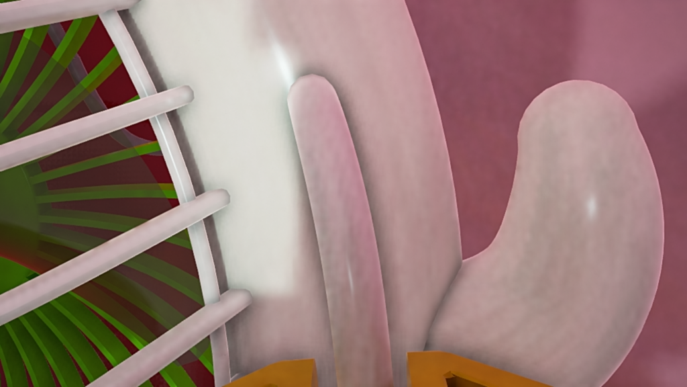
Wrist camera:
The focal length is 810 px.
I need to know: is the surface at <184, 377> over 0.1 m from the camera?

yes

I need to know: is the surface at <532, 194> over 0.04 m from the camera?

yes

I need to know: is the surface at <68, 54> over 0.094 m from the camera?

yes

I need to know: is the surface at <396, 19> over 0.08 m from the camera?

yes

